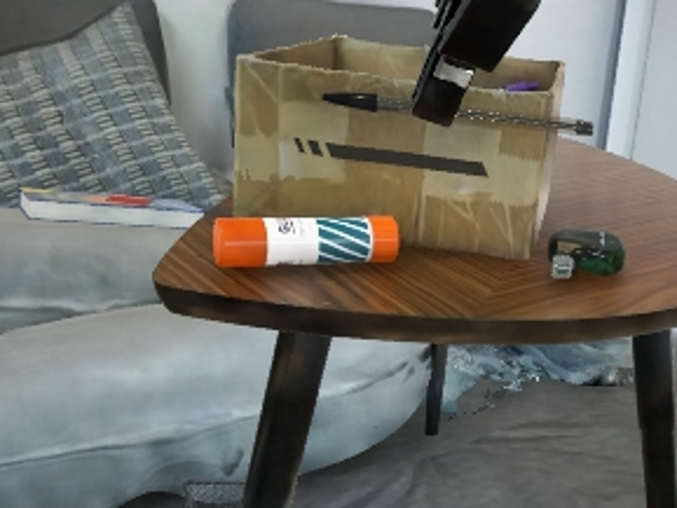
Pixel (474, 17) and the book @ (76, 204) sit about 40 inches from each other.
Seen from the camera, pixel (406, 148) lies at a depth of 22 inches.
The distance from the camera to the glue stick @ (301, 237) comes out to 21 inches.
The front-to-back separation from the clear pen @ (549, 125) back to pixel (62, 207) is 33 inches.
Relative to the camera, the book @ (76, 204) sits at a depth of 52 inches.
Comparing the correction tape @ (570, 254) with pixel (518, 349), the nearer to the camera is the correction tape @ (570, 254).
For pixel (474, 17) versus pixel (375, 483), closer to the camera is pixel (474, 17).
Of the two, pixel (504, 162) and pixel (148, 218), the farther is pixel (148, 218).
